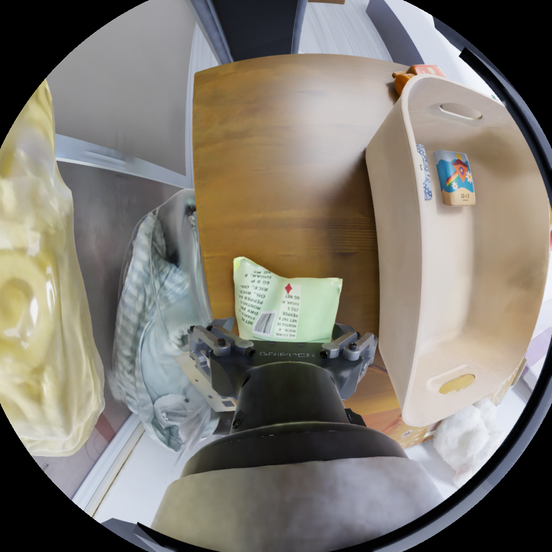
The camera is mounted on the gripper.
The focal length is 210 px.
displacement to the surface at (151, 214), fingertip origin, gripper axes
I need it in centimeters. Positive means right and down and forward.
-27.2, -16.1, +16.9

Which way is the surface at (194, 373) from the gripper, left or right?
left

How far does the arm still need to advance before the fingertips are even with the surface at (194, 373)? I need it in centimeters.
9.1

Which way should you move, and how far in each direction, so you point directly at the surface at (145, 375)? I need it in centimeters. Positive means right and down.
-26.0, +15.7

What is the projected distance from the fingertips to the surface at (145, 375) along the approach direction? I need it in centimeters.
7.5

